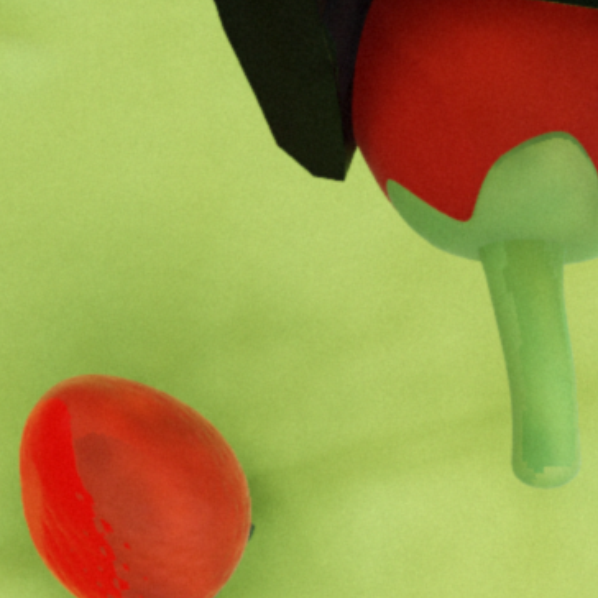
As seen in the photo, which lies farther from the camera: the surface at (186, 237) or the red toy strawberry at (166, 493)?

the surface at (186, 237)

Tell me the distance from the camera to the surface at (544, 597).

11.3 inches

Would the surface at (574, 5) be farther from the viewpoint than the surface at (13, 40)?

nope

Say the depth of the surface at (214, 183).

13.4 inches

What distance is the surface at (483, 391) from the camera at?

12.2 inches

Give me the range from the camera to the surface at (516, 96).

9.0 inches

